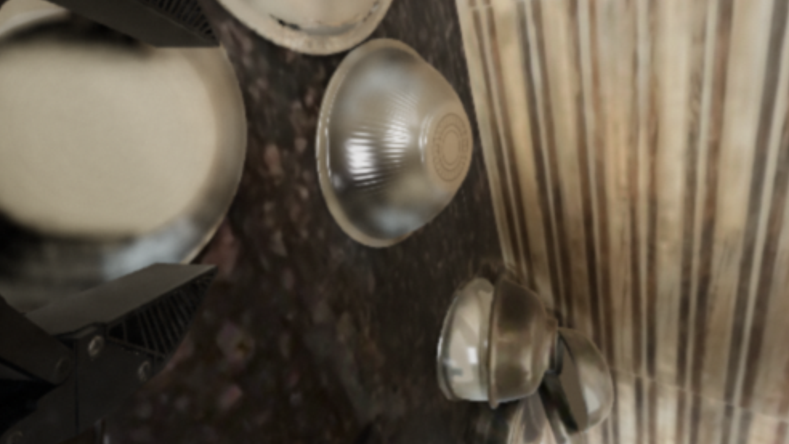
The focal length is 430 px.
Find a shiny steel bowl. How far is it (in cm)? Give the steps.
Position in the image: (469, 334)
Edges: (460, 400), (467, 282)
Size in pixels = sqrt((467 - 460)^2 + (400 - 282)^2) = 118 px
Real size: about 13.7 cm
Depth = focal length * real size / size in pixels = 430 * 13.7 / 118 = 49.9 cm
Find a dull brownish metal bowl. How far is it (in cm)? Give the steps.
Position in the image: (523, 350)
Edges: (519, 398), (524, 287)
Size in pixels = sqrt((524 - 519)^2 + (398 - 287)^2) = 111 px
Real size: about 12.3 cm
Depth = focal length * real size / size in pixels = 430 * 12.3 / 111 = 47.6 cm
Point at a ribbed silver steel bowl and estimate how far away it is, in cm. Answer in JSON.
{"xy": [372, 114], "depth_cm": 32.1}
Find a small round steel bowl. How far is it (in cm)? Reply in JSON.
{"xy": [590, 403], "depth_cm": 47.9}
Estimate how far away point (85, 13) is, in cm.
13.4
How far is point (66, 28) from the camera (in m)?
0.155
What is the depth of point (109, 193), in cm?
17.0
